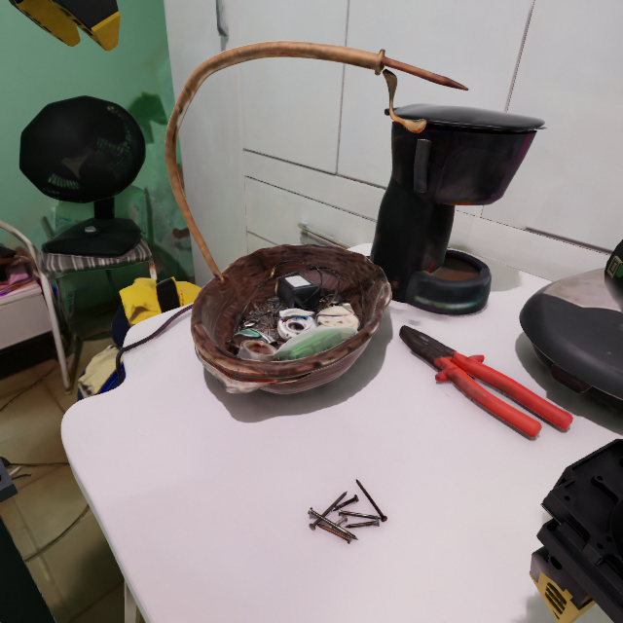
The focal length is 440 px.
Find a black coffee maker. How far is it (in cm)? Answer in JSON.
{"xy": [471, 137], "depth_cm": 52.4}
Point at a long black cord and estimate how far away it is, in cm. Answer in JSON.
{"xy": [155, 334], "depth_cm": 54.9}
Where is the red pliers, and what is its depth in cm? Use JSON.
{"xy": [439, 359], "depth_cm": 51.1}
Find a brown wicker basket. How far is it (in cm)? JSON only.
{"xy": [255, 267], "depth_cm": 62.3}
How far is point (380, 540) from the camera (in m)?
0.335
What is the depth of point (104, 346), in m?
1.702
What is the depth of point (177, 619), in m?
0.283
